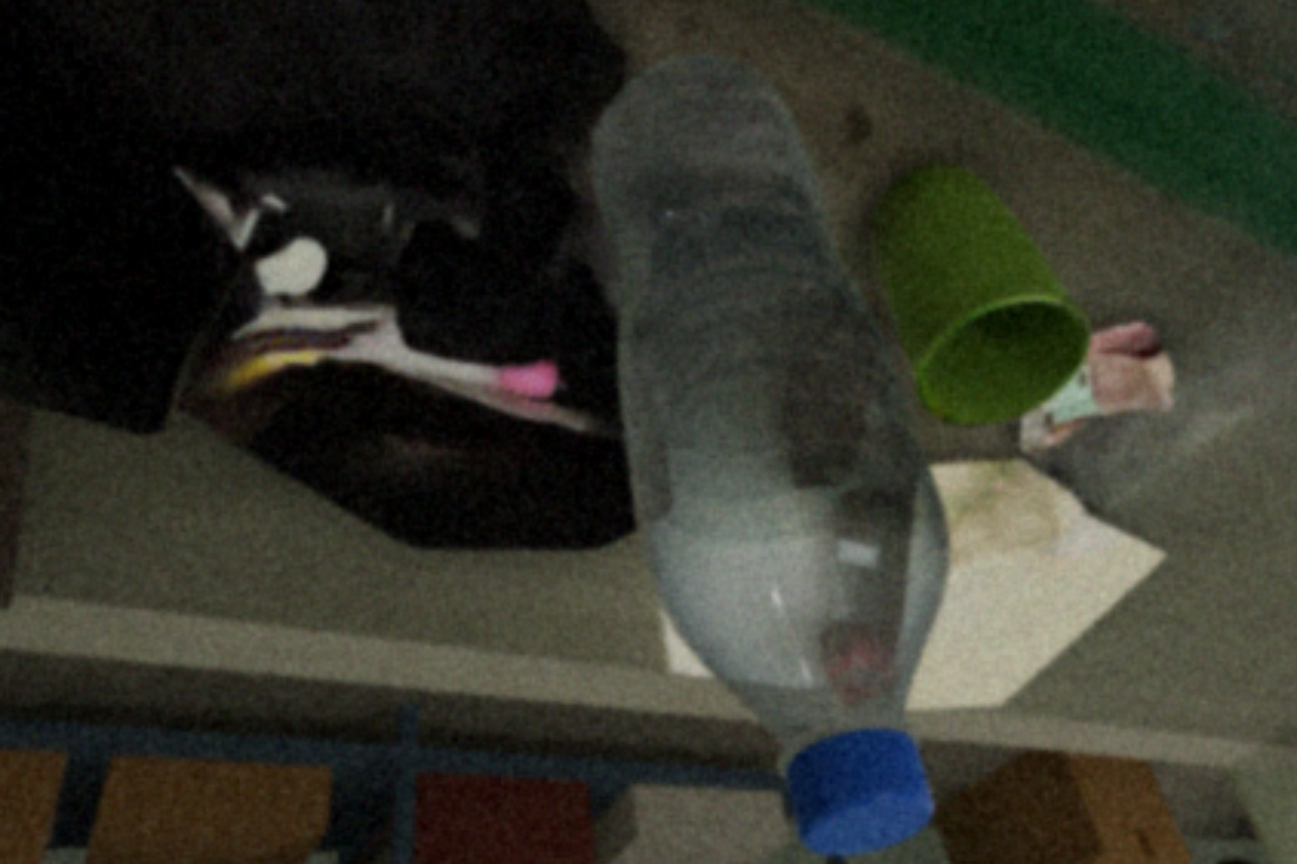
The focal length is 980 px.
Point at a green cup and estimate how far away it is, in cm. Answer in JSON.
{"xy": [994, 287], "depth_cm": 36.9}
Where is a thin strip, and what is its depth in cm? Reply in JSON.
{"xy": [520, 407], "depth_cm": 48.1}
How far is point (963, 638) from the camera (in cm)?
74.1
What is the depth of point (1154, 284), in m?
0.518
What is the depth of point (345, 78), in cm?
33.8
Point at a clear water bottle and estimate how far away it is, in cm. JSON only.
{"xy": [772, 502], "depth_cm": 22.9}
